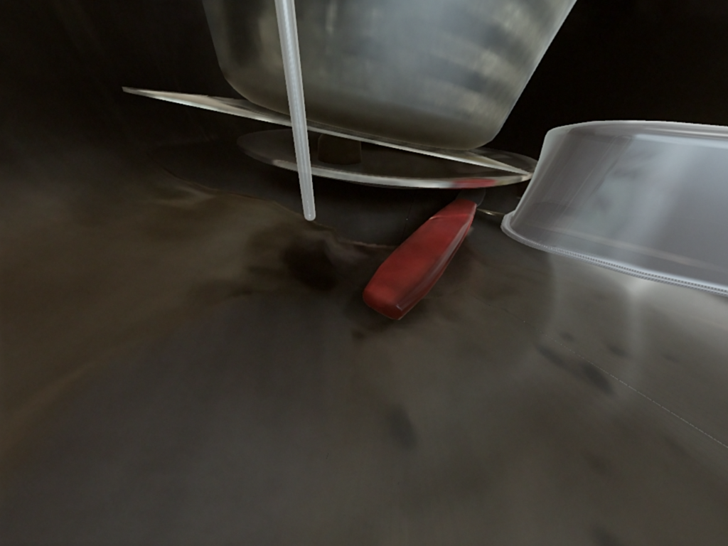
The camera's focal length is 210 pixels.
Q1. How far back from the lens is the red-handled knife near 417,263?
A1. 0.076 m

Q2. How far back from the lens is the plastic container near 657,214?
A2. 0.074 m

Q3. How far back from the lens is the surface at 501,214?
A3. 0.134 m

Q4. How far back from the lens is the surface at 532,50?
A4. 0.107 m

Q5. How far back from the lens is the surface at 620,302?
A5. 0.086 m

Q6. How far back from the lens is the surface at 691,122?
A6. 0.126 m

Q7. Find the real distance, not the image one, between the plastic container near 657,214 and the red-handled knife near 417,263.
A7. 0.085 m

